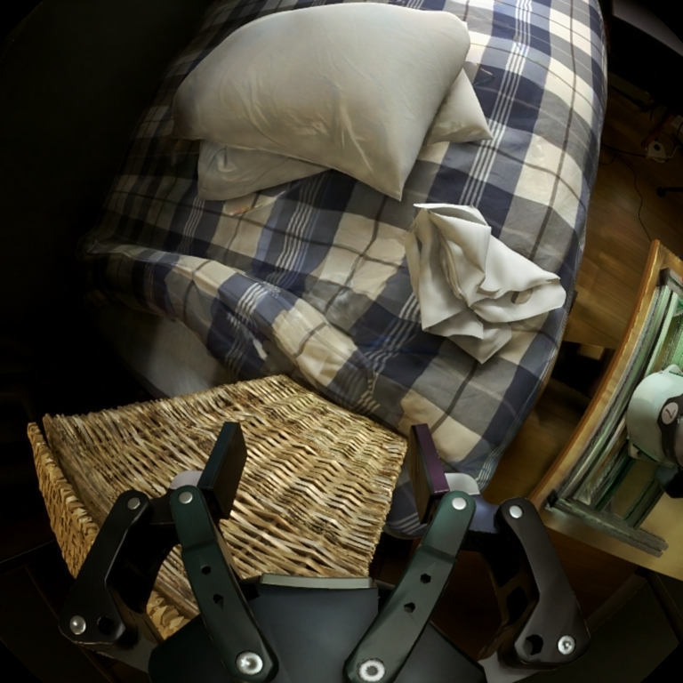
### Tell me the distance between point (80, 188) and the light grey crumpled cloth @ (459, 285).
55.5 inches

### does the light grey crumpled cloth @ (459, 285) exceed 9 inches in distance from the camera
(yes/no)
yes

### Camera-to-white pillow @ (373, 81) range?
15.8 inches

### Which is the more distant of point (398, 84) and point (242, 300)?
point (242, 300)

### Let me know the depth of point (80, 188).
33.4 inches

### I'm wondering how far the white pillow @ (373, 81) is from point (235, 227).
17.6 inches

